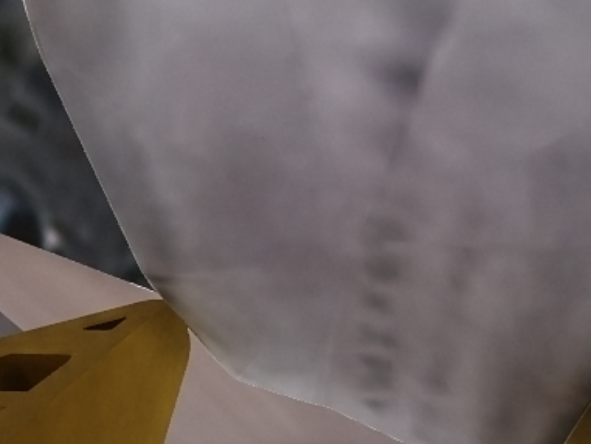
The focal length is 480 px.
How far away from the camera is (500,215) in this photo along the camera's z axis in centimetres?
5.6

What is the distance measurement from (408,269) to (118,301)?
0.17 meters

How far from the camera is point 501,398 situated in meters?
0.07

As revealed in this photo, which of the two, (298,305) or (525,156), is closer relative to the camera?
(525,156)

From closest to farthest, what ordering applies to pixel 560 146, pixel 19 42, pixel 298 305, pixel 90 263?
pixel 560 146, pixel 298 305, pixel 19 42, pixel 90 263

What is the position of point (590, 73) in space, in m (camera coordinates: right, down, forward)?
(0.030, -0.015, 0.043)

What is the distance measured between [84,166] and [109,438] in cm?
11.1

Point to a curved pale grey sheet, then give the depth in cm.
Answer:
(352, 101), 5.7 cm

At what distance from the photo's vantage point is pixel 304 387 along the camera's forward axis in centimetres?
9.6

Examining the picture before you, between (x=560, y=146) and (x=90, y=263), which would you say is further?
(x=90, y=263)

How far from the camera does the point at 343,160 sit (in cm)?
6.3

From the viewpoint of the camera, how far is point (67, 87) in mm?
66

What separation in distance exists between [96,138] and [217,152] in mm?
16

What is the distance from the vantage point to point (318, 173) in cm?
6.5

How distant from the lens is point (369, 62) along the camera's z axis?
0.177 feet

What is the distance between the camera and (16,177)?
184 millimetres

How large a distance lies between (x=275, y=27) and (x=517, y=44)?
1.08 inches

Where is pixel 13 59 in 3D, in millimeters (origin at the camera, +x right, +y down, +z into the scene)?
(-78, -48, 159)
